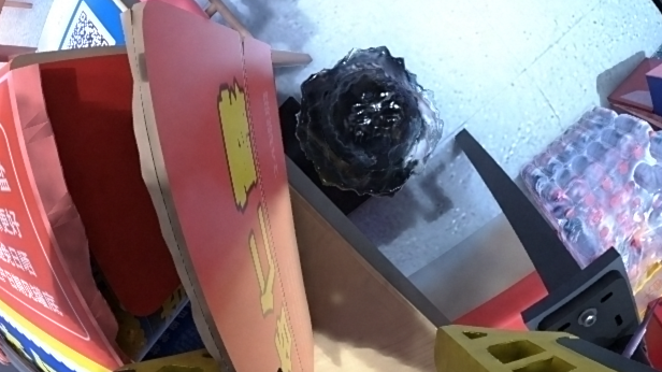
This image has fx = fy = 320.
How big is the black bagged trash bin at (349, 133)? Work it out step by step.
True size ≈ 28.3 cm
Edges: (333, 67), (406, 181)
Size in pixels = √((406 − 333)² + (181 − 67)²) = 135 px
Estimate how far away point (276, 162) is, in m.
0.15
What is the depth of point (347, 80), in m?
0.75
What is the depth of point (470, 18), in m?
0.74
